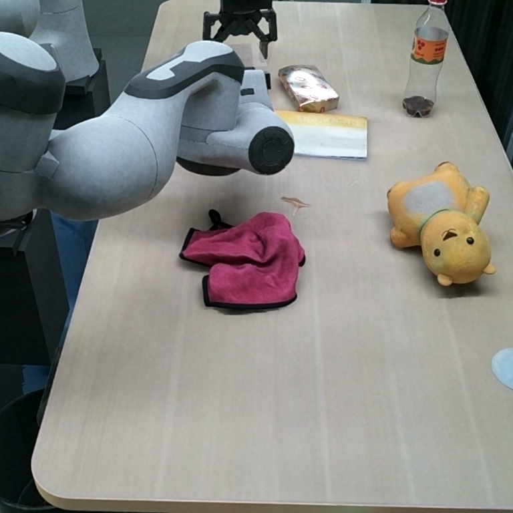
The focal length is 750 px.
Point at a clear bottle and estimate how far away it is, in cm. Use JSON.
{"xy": [437, 33], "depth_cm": 133.7}
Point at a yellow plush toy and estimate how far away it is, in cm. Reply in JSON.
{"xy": [454, 233], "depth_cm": 104.3}
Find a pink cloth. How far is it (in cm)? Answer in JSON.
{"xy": [240, 259], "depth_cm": 108.1}
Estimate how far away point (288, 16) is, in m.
1.809
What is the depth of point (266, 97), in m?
1.157
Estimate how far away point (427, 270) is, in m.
1.117
